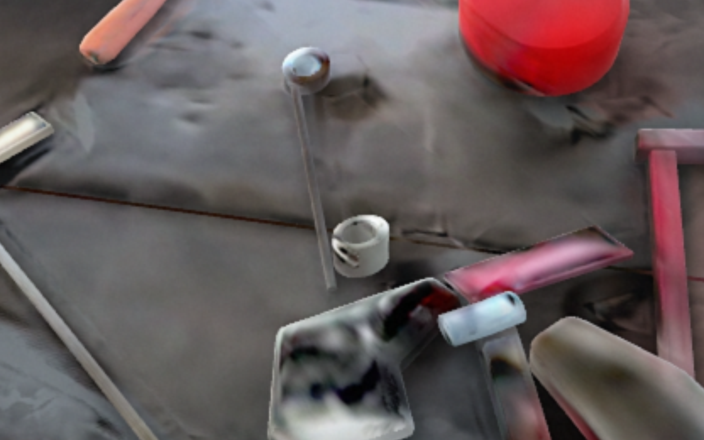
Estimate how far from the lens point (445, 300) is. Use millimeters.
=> about 451 mm
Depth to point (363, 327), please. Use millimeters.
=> about 442 mm
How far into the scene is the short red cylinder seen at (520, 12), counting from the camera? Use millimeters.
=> about 524 mm
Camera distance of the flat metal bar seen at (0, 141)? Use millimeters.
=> about 538 mm
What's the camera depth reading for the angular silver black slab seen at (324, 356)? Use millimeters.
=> about 435 mm
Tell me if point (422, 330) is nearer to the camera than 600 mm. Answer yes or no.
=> yes
